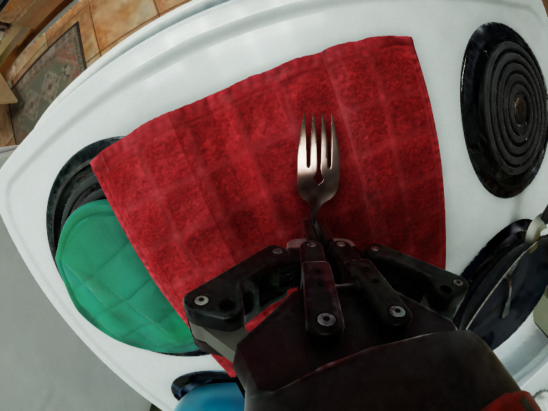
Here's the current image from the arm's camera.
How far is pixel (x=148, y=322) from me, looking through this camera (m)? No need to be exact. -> 0.19 m
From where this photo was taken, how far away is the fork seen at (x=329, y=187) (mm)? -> 146 mm
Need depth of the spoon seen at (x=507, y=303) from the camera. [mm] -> 219 mm
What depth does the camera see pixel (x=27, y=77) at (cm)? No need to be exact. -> 81 cm
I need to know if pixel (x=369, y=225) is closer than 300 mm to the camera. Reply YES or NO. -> YES
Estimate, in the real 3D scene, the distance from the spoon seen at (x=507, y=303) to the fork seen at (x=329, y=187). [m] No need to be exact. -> 0.35 m
